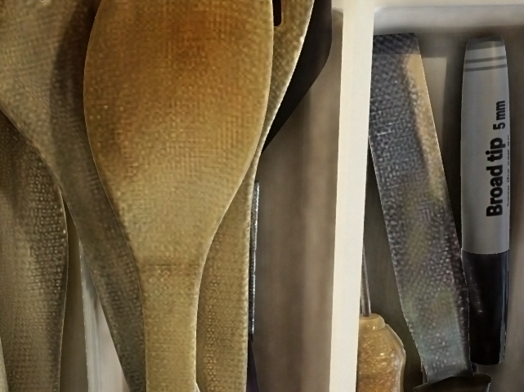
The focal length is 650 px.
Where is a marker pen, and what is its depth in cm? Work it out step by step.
Position in the image: (490, 322)
Opposite edges: (485, 37), (485, 365)
Span in pixels = 365 - 37 = 328 px
Physical span ≈ 13.8 cm
Depth = focal length × physical span / span in pixels = 650 × 13.8 / 328 = 27.3 cm
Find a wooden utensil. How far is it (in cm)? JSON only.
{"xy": [205, 76], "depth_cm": 19.5}
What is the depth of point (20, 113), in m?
0.22
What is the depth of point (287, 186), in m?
0.28
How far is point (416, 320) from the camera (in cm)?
27.2
